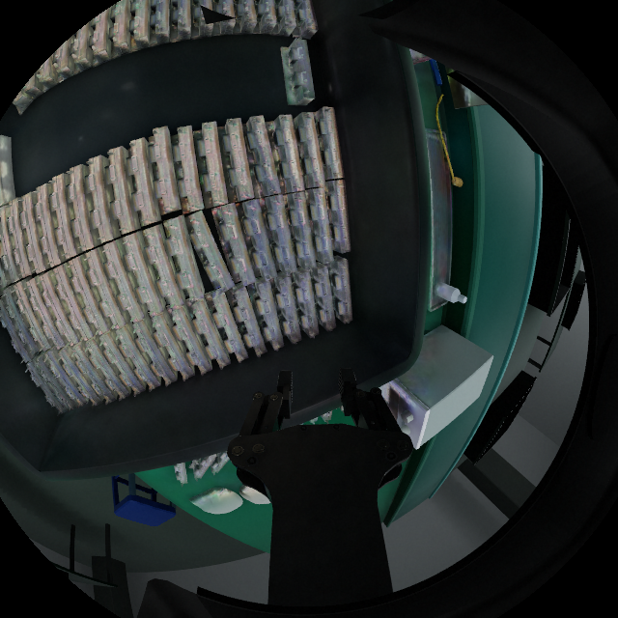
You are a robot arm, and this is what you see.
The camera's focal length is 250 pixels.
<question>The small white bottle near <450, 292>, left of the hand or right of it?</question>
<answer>right</answer>
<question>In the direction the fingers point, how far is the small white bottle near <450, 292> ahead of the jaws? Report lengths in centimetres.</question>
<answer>approximately 26.0 cm</answer>
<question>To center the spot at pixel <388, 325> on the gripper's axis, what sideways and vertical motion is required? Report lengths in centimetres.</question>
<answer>right by 9.2 cm, down by 2.3 cm</answer>
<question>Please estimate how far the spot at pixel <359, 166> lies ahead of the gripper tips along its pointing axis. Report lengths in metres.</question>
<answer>approximately 0.141 m</answer>
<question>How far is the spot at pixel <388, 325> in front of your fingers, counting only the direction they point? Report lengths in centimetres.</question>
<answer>approximately 11.3 cm</answer>
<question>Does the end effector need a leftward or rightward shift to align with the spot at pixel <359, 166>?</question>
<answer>right</answer>
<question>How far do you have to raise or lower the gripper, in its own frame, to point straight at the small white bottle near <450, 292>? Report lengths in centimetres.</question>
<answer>down by 3.5 cm</answer>
